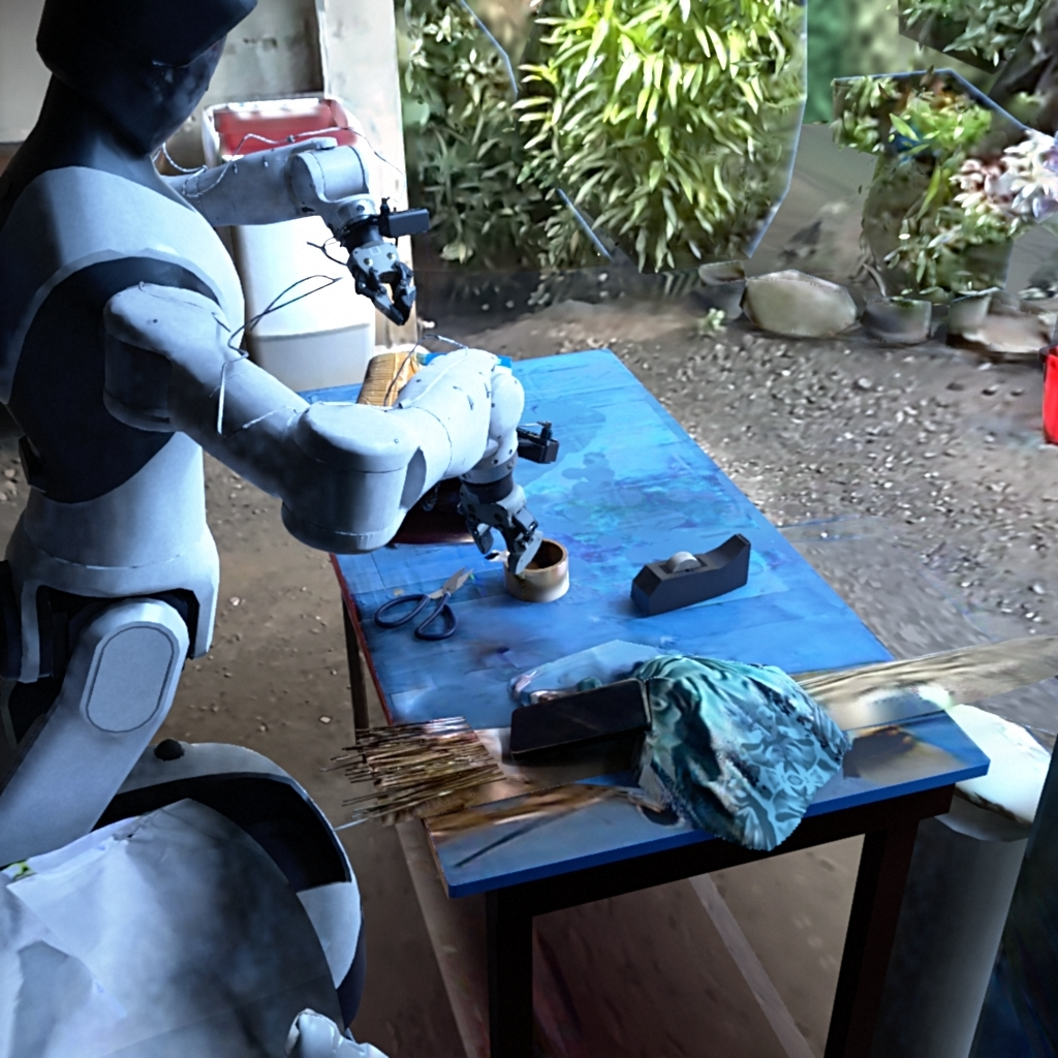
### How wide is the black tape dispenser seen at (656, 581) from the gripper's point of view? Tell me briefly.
0.07 meters, roughly.

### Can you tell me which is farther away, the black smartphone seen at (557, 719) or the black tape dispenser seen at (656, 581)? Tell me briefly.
The black tape dispenser, it's more distant.

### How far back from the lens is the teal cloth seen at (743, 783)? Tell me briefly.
1.27 meters or so.

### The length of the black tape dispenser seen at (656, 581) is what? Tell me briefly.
0.17 meters end to end.

